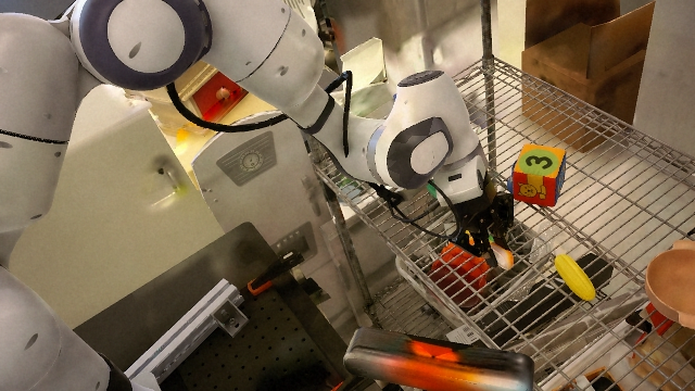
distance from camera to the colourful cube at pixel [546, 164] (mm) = 1011
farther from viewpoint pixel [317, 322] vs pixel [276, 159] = pixel [276, 159]
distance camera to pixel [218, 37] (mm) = 604
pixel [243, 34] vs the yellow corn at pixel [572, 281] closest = pixel [243, 34]
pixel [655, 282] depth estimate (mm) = 883
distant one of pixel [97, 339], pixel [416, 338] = pixel [97, 339]
